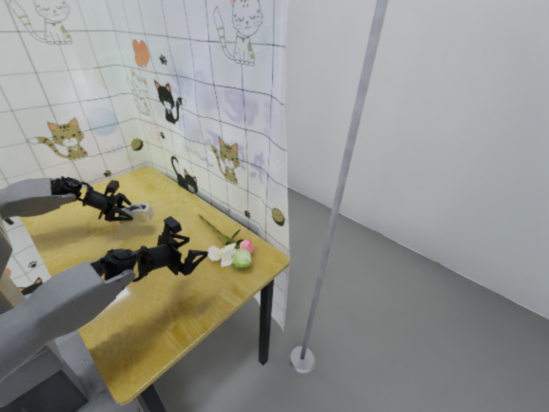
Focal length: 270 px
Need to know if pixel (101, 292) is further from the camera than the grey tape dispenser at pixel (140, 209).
no
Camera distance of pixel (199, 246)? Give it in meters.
0.974 m
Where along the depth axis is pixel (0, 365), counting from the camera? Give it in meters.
0.450 m
